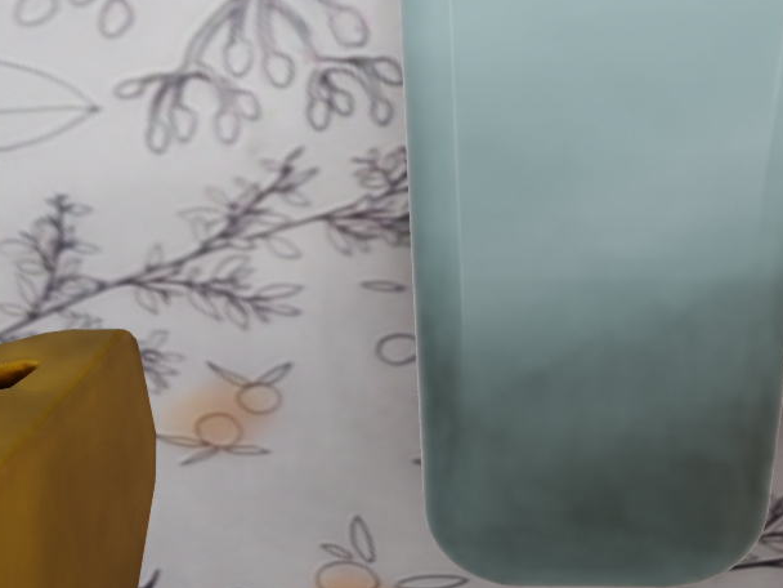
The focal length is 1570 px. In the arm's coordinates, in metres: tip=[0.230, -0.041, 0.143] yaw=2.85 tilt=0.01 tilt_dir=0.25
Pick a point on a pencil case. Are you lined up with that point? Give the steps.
Pencil case: at (630, 342)
Going straight down, the gripper lands at: (562, 94)
Error right in the picture: about 0.007 m
Error up in the picture: about -0.031 m
Picture right, in the arm's axes = (cos(yaw), sin(yaw)) = (cos(2.85), sin(2.85)) = (-0.958, 0.287)
Picture up, in the arm's axes = (-sin(yaw), cos(yaw)) = (-0.287, -0.958)
Move = error right * picture right + error up * picture up = 0.007 * (-0.958, 0.287) + (-0.031) * (-0.287, -0.958) = (0.002, 0.032) m
New position = tip + move = (0.230, -0.041) + (0.002, 0.032) = (0.232, -0.009) m
Length of the move = sqrt(0.002^2 + 0.032^2) = 0.032 m
Lined up (within 0.02 m)? 0.032 >= 0.02, so no
